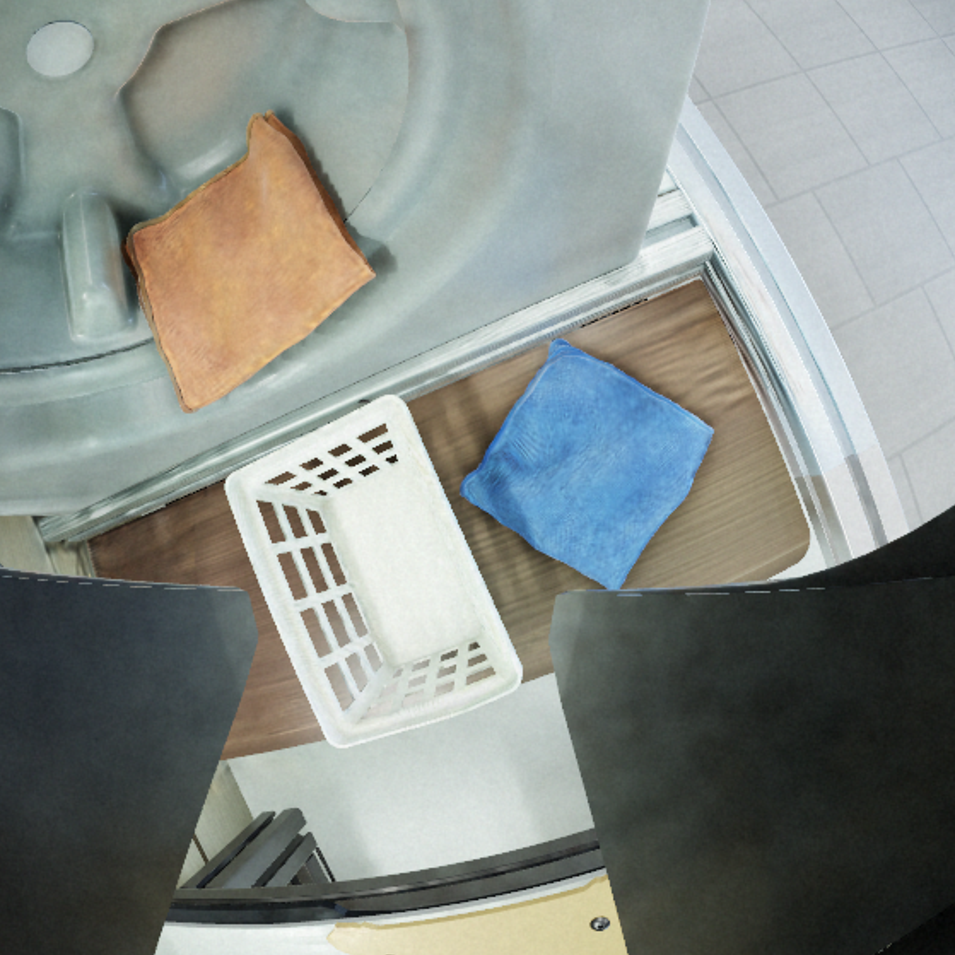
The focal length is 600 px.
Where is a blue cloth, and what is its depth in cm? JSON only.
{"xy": [588, 462], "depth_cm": 30.3}
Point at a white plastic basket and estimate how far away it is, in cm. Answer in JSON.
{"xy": [404, 535], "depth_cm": 32.4}
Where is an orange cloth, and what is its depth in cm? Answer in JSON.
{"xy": [267, 209], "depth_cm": 23.3}
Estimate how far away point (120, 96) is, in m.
0.21
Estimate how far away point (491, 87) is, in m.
0.15
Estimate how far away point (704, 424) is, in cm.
29.1
